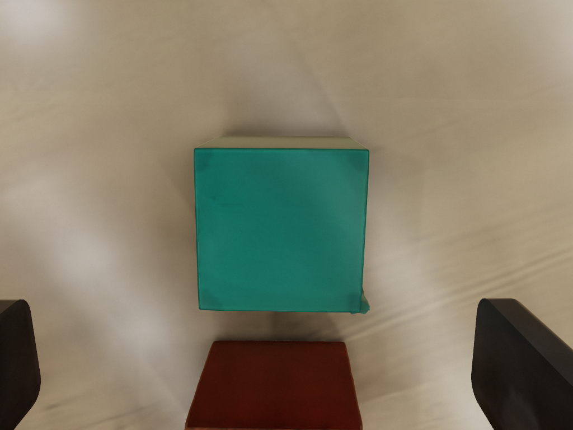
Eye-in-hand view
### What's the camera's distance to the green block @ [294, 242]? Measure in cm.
around 12.4 cm

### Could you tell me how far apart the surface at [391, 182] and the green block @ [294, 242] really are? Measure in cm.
around 5.6 cm

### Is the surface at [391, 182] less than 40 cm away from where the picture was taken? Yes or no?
yes

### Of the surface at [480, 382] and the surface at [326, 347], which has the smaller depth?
the surface at [480, 382]

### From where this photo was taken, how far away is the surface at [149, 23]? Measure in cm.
around 15.4 cm

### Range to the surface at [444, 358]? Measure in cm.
around 18.0 cm

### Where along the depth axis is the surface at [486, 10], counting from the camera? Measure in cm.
around 15.1 cm

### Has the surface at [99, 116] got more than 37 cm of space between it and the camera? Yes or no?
no

